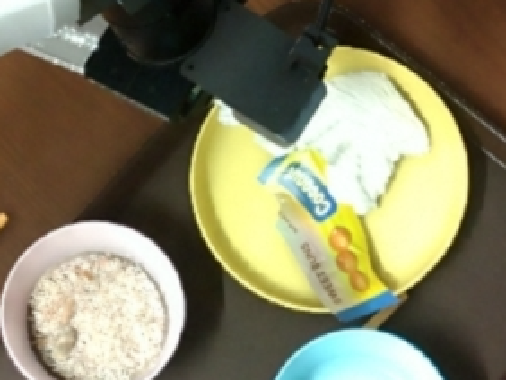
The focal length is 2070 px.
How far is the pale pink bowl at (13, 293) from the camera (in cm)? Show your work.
Real span ~ 12.0 cm
Edges: (0, 311), (184, 311)
Span in pixels = 184 - 0 = 184 px
Depth = focal length * real span / span in pixels = 2070 * 12.0 / 184 = 135.0 cm
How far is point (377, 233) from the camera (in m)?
1.39
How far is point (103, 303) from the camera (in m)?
1.37
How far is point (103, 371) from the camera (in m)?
1.37
